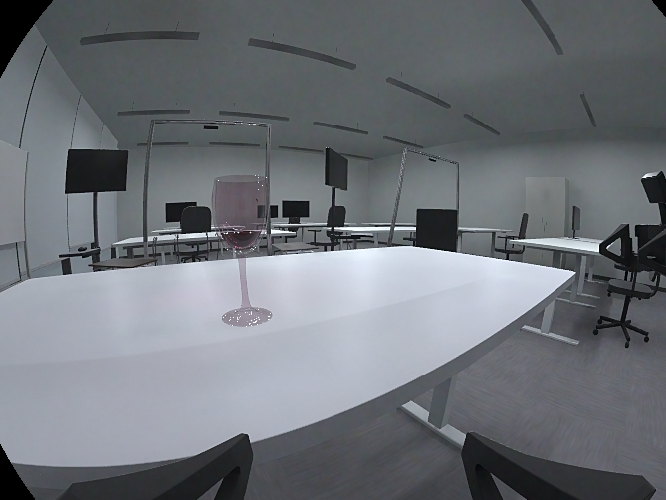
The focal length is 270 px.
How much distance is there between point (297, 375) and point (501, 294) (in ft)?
1.400

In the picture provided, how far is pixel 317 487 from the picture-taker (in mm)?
710

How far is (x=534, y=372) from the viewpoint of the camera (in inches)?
50.25

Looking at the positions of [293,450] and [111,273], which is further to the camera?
[111,273]

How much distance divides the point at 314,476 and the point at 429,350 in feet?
2.947

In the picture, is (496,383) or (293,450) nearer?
(293,450)

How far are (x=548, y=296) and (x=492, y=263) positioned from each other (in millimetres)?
402

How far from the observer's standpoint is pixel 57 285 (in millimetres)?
469

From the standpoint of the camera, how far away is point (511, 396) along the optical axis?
1100 millimetres

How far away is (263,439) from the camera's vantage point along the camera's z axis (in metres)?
0.144

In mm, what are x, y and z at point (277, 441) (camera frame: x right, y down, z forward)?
(-40, 127, 150)

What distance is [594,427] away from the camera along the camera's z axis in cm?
65.8

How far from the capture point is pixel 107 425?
122 millimetres

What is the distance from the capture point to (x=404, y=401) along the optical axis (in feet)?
0.692

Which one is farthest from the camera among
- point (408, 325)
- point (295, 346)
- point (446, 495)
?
point (446, 495)

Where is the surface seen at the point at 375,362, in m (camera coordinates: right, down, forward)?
(0.041, 0.109, 0.249)

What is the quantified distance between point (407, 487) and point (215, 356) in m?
0.926
